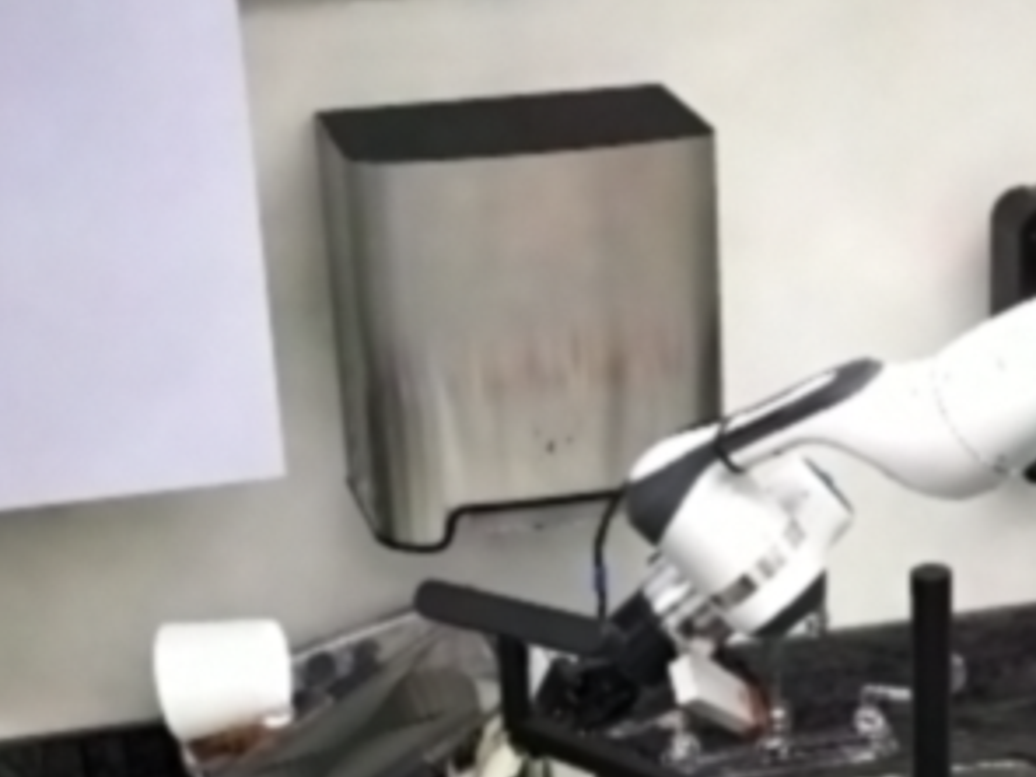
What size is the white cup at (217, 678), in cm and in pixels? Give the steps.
Actual size: about 12.4 cm
Endpoints: (158, 683), (290, 674)
Size in the image = sqrt((290 - 158)^2 + (683 - 674)^2) = 132 px
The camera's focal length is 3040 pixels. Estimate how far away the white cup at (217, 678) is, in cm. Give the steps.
Distance from the camera = focal length * actual size / size in the image = 3040 * 12.4 / 132 = 285.6 cm
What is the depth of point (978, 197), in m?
3.044
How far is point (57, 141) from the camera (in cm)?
244.1
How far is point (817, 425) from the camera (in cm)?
234.7
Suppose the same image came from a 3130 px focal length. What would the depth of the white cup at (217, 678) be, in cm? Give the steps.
Distance from the camera = focal length * actual size / size in the image = 3130 * 12.4 / 132 = 294.0 cm
